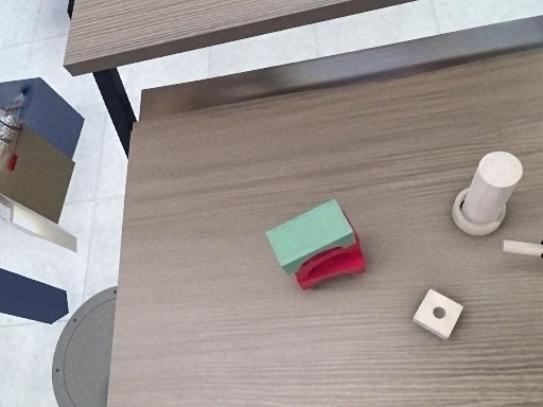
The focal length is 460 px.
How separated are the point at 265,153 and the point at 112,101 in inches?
7.48

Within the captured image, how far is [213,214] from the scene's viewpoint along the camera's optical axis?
0.476 m

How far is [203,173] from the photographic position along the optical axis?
0.499 metres

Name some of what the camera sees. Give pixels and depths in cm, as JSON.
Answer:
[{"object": "cube", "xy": [445, 313], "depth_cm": 37.2}, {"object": "thin wooden stick", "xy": [520, 245], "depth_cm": 34.6}, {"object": "wooden ring", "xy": [466, 226], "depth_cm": 39.9}, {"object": "thick wooden cylinder", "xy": [487, 183], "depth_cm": 33.1}]

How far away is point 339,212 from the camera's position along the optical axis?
0.350m

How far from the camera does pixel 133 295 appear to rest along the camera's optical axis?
461 millimetres

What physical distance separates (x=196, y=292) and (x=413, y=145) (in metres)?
0.258

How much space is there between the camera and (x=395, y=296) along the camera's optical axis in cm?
40.3

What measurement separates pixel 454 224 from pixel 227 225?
0.217m

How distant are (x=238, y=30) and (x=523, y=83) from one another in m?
0.287

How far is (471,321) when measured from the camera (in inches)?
15.02

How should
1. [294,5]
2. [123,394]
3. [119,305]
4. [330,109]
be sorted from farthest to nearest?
[330,109], [119,305], [123,394], [294,5]

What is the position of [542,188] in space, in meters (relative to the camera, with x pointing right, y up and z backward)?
(0.243, 0.014, -0.411)

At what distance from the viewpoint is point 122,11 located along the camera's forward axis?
43.5 cm

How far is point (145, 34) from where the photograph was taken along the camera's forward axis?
41.5 centimetres

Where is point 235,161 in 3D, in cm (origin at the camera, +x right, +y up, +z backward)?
(-3.8, 4.5, -49.5)

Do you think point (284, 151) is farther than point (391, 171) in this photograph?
Yes

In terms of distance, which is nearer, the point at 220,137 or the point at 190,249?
the point at 190,249
